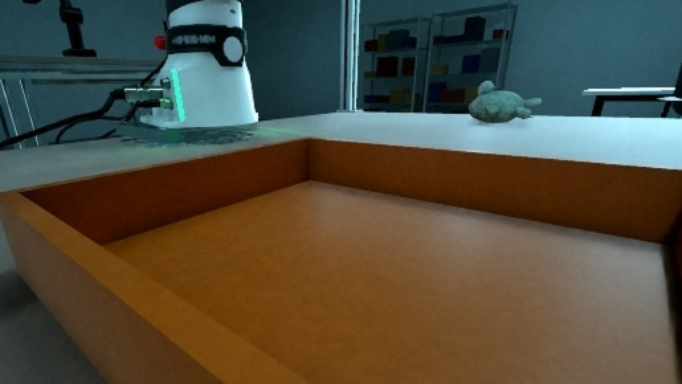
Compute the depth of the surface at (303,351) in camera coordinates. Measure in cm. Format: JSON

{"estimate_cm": 10.1}

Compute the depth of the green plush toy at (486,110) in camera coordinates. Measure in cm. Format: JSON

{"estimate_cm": 74.0}

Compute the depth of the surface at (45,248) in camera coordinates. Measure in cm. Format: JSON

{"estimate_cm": 9.4}

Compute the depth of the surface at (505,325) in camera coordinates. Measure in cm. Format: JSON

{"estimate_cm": 12.0}

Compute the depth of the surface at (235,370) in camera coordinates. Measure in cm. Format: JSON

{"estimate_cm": 4.8}

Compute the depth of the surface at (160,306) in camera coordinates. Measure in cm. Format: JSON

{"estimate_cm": 6.2}

